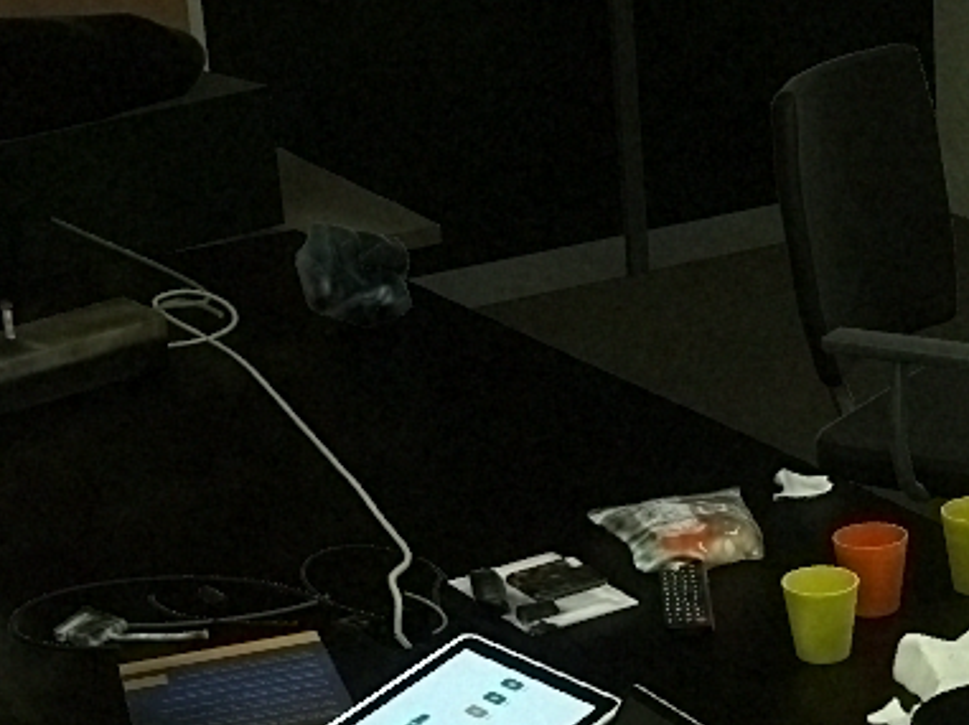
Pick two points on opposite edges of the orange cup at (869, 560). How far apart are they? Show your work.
True span: about 10.6 cm
Edges: (869, 524), (869, 618)
Span in pixels = 618 - 524 = 94 px
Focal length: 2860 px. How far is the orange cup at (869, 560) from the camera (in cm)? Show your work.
Depth = focal length * true span / span in pixels = 2860 * 10.6 / 94 = 322.5 cm
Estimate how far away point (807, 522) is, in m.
3.306
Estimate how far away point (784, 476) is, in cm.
341.1
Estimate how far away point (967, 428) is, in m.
4.361
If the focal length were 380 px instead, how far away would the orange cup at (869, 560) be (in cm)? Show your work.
Depth = focal length * true span / span in pixels = 380 * 10.6 / 94 = 42.9 cm
